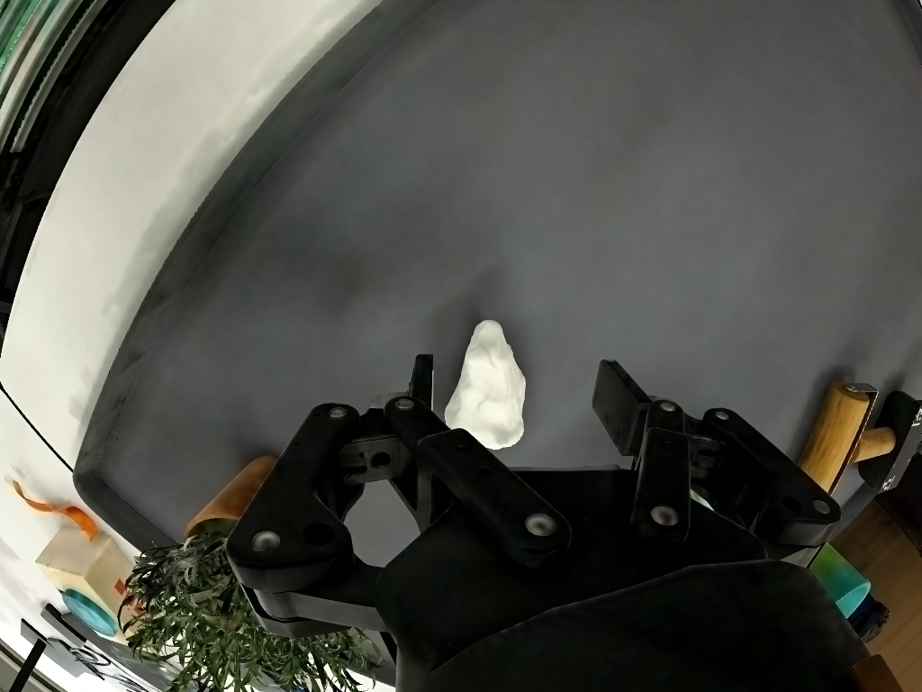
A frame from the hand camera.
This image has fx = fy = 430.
1. Is my end effector aligned on the surface at (456, 378) inside 2 centimetres? Yes or no?
no
2. Is my end effector aligned on the surface at (327, 151) inside 5.1 centimetres? Yes or no?
no
3. the move, not forward, that aims the claw at the wooden roller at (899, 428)? Write numbers in words.
forty centimetres right, nine centimetres down
4. What's the depth to the surface at (327, 151)? Write numbers in words.
nineteen centimetres
5. What move in the plane normal to the approach direction makes the tool tip face the surface at (760, 24) head-on? Write numbers in words.
sixteen centimetres right, nineteen centimetres up
